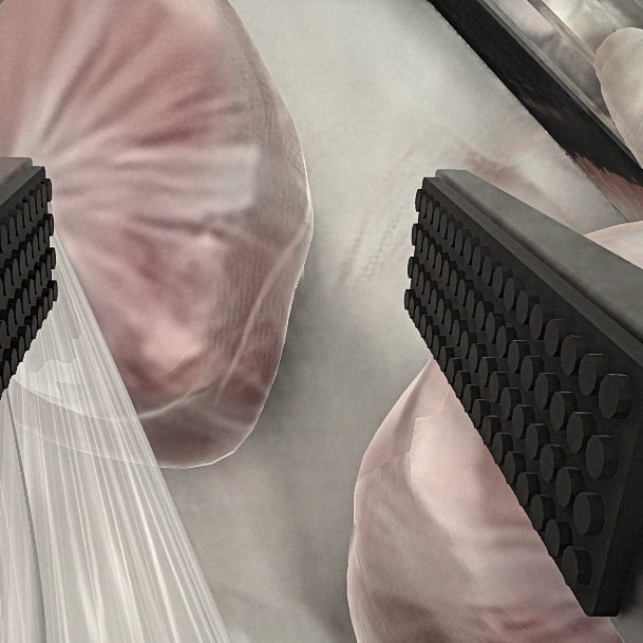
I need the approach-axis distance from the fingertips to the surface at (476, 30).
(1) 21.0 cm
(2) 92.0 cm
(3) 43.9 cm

(1)

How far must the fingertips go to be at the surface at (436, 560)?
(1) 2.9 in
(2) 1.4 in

(1)

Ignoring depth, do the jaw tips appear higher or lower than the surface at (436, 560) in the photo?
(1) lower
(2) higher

(2)

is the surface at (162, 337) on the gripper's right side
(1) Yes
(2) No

(2)

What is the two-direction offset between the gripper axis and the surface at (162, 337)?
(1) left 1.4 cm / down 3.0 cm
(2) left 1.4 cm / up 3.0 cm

(1)

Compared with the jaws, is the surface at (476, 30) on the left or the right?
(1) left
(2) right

(2)

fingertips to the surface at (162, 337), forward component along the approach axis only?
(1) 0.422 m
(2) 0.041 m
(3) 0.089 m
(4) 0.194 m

(2)

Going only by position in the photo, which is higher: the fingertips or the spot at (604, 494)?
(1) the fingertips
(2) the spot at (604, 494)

(1)

